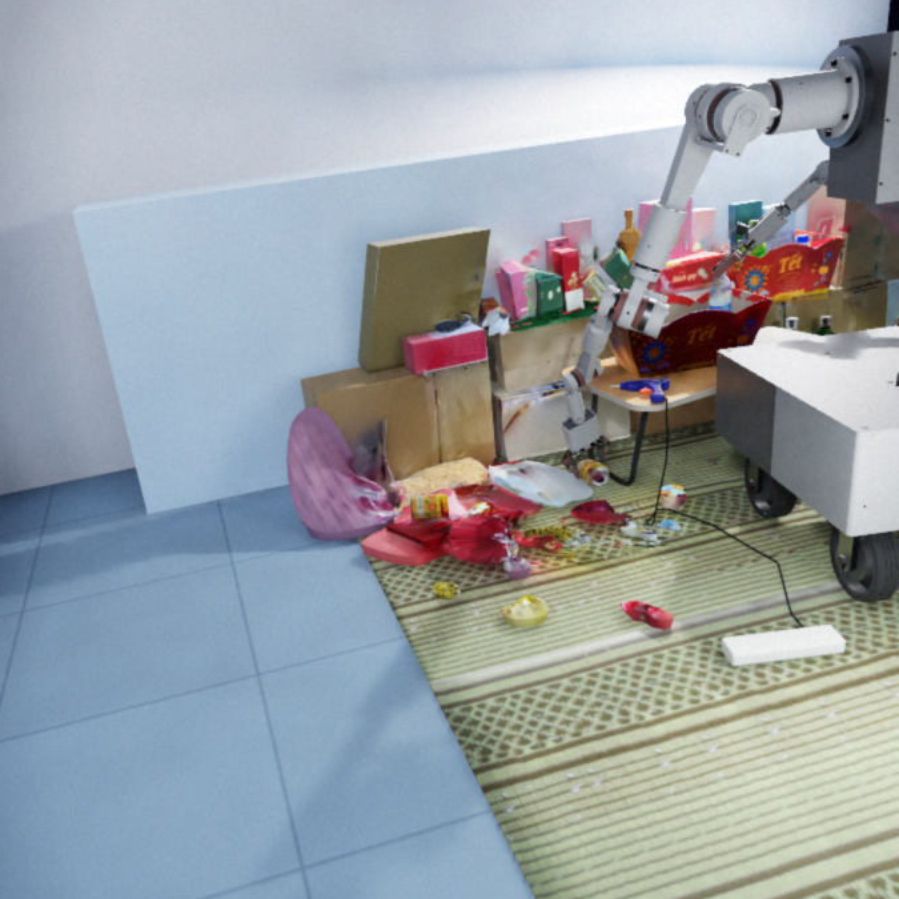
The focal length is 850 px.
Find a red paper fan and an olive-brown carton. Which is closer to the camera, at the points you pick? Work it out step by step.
Red paper fan: at (476, 548), depth ≈ 193.1 cm
Olive-brown carton: at (453, 263), depth ≈ 224.9 cm
Comparison: 193.1 < 224.9
Closer to the camera: red paper fan
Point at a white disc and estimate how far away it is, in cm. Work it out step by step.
Position in the image: (550, 493)
Edges: (487, 471), (590, 496)
Span in pixels = √((590 − 487)² + (496 − 471)²) = 106 px
True span ≈ 27.4 cm
Depth = focal length × true span ÷ span in pixels = 850 × 27.4 ÷ 106 = 219.7 cm
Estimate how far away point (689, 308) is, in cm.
229.3
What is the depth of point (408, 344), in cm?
226.0
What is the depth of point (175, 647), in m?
1.787
